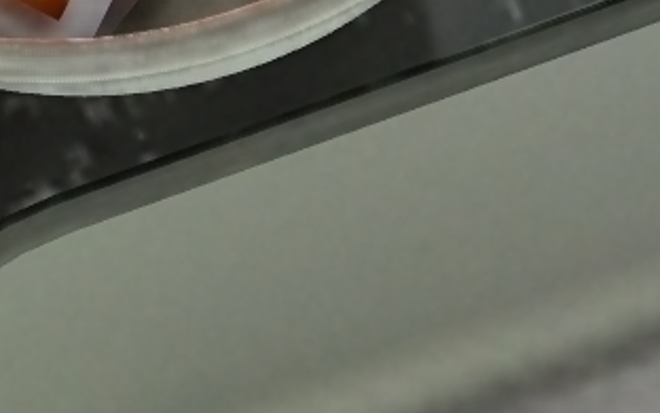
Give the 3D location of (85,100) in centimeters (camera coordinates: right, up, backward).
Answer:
(-3.0, 1.3, -43.5)

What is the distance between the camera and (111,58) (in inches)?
13.34

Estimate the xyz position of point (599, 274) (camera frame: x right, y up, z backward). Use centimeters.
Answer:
(4.2, -1.0, -54.7)

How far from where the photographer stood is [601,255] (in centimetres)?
53.9

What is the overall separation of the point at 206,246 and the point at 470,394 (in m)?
0.097

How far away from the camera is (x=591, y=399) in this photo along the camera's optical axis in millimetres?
562

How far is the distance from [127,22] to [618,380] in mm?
192

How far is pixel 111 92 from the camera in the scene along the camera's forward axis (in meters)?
0.365

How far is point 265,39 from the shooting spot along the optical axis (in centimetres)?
34.1

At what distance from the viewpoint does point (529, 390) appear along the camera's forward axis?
0.559 meters

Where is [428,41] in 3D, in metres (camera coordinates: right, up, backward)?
(0.012, 0.020, -0.435)

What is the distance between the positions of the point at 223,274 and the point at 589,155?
5.4 centimetres

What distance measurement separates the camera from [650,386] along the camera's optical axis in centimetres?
56.3

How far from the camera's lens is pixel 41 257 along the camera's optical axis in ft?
1.486

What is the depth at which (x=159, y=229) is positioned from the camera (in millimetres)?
460
